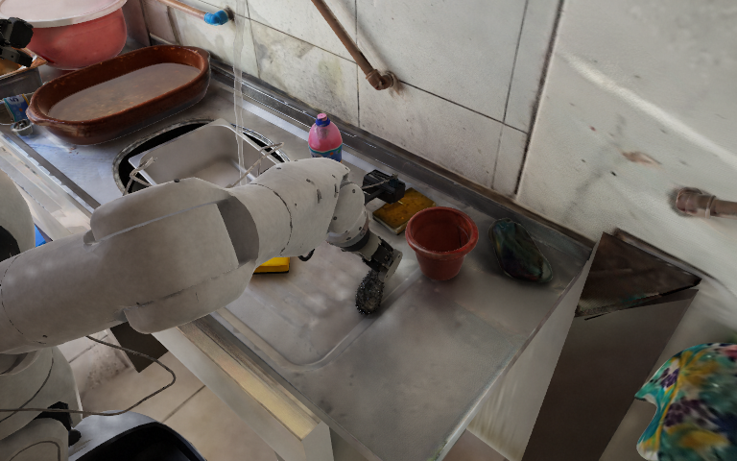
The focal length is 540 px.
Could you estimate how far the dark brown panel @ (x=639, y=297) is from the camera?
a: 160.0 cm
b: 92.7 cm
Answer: b
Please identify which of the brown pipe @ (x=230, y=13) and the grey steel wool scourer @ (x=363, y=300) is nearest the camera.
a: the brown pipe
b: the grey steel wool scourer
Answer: b
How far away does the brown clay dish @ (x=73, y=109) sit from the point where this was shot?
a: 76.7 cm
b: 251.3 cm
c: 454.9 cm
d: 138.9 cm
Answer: d
